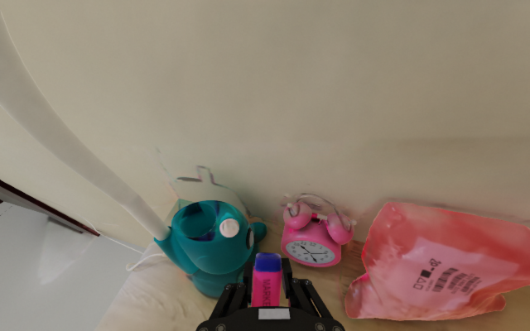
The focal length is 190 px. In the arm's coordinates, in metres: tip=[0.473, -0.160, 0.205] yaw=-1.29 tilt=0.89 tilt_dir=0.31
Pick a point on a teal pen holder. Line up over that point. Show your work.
Teal pen holder: at (209, 238)
Spot straight below the gripper: (268, 288)
Offset right in the picture ≈ -0.070 m
Offset up in the picture ≈ 0.040 m
Picture right, in the arm's axes = (cos(yaw), sin(yaw)) = (cos(-1.29), sin(-1.29)) = (0.277, -0.961)
Picture up, in the arm's axes = (-sin(yaw), cos(yaw)) = (0.961, 0.277)
Move = offset right × picture right + offset up × picture up = -0.070 × (0.277, -0.961) + 0.040 × (0.961, 0.277) = (0.019, 0.078) m
Goal = tip + move = (0.473, -0.160) + (0.019, 0.078) = (0.492, -0.082) m
Distance to move = √(0.019² + 0.078²) = 0.080 m
Lined up to begin with (within 0.02 m)? 0.080 ≥ 0.02, so no
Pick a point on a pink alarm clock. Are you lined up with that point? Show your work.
Pink alarm clock: at (323, 242)
Spot straight below the gripper: (268, 288)
Offset right in the picture ≈ 0.072 m
Offset up in the picture ≈ 0.036 m
Picture right, in the arm's axes = (cos(yaw), sin(yaw)) = (cos(-1.29), sin(-1.29)) = (0.277, -0.961)
Picture up, in the arm's axes = (-sin(yaw), cos(yaw)) = (0.961, 0.277)
Move = offset right × picture right + offset up × picture up = 0.072 × (0.277, -0.961) + 0.036 × (0.961, 0.277) = (0.055, -0.059) m
Goal = tip + move = (0.473, -0.160) + (0.055, -0.059) = (0.528, -0.219) m
Distance to move = √(0.055² + (-0.059)²) = 0.081 m
Lined up (within 0.02 m)? 0.081 ≥ 0.02, so no
